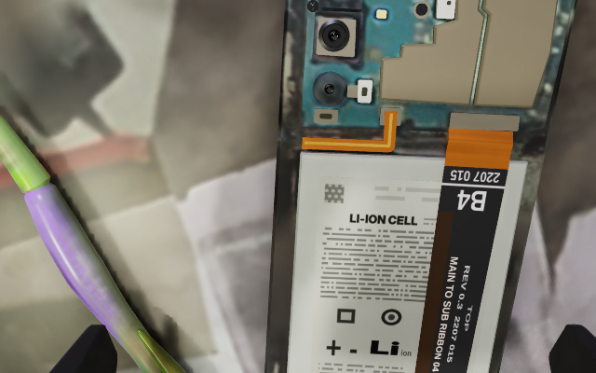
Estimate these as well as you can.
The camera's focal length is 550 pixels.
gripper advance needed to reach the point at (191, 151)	5.5 cm.
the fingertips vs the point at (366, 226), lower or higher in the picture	Lower.
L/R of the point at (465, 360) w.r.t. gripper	Right.
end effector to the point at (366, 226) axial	4.0 cm.
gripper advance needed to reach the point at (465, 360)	2.0 cm.
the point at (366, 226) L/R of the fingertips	Right.
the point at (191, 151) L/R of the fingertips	Left.
